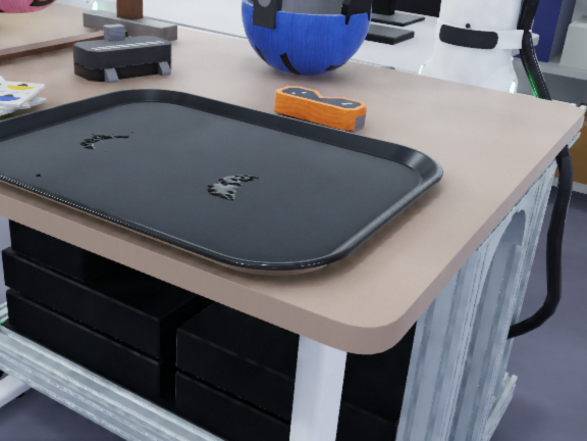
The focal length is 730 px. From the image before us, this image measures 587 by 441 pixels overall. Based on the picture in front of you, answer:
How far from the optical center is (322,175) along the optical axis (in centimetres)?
58.8

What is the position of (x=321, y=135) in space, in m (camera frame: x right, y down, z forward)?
(0.026, -0.078, 0.665)

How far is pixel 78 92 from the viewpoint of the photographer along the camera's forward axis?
2.491 feet

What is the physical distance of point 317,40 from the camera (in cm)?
83.2

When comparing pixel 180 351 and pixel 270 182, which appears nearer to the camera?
pixel 270 182

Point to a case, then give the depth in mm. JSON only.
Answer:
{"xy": [94, 66], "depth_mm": 792}

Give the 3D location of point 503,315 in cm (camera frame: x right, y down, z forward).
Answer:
(35.2, 15.9, 122.8)

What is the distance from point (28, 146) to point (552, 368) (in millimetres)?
1639

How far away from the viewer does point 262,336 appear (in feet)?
4.349

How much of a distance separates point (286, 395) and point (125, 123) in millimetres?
703

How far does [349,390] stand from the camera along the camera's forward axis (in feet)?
3.955

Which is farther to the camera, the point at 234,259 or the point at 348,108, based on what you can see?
the point at 348,108

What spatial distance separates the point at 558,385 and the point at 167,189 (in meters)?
1.562

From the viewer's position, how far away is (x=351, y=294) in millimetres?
425

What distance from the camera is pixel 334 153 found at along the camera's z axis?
636mm

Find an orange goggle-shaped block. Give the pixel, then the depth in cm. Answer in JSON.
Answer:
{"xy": [337, 118], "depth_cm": 69.7}

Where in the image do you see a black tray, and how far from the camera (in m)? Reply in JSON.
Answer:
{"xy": [171, 147], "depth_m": 0.619}

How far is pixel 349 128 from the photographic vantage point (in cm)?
69.8

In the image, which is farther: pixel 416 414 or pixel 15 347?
pixel 15 347

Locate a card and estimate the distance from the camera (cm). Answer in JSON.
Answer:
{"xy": [7, 98], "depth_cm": 65.9}

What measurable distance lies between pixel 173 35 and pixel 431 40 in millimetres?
1001
